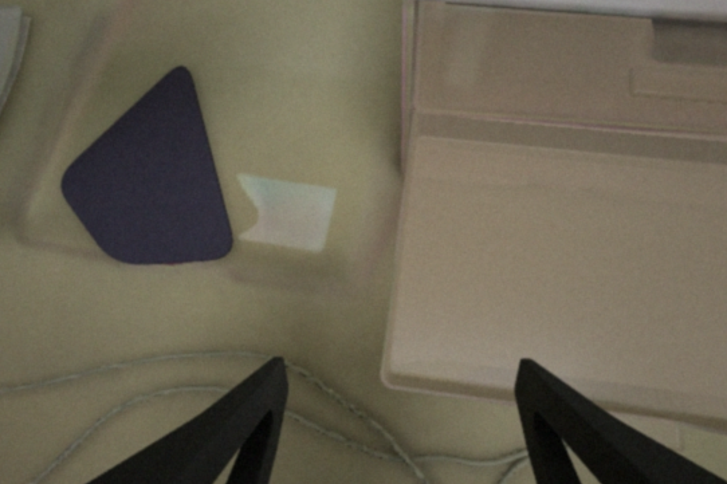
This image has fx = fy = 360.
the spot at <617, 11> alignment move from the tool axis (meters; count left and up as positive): [-0.07, 0.10]
